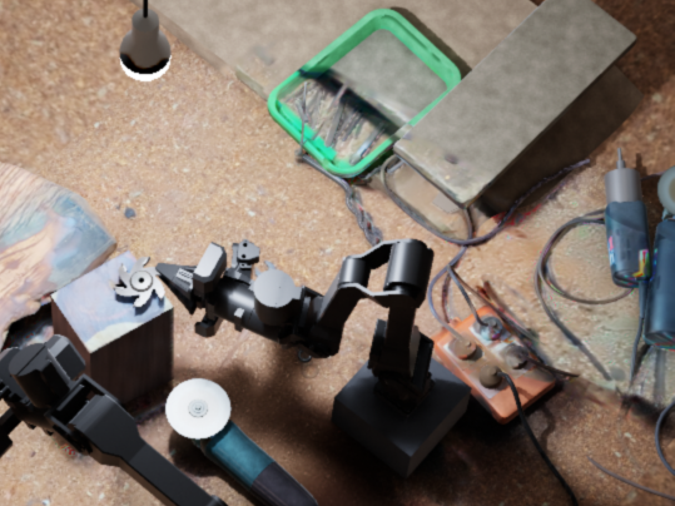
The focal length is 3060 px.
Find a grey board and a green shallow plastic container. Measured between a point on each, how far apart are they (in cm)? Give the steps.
Grey board: at (452, 143), depth ≈ 454.1 cm
Green shallow plastic container: at (403, 88), depth ≈ 467.8 cm
Gap in the image plane ≈ 10.8 cm
Depth gap = 467.8 - 454.1 = 13.7 cm
Straight-line distance = √(gap in the image plane² + depth gap²) = √(10.8² + 13.7²) = 17.4 cm
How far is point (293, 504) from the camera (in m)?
4.346
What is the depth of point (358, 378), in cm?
438.9
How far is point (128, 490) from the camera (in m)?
4.420
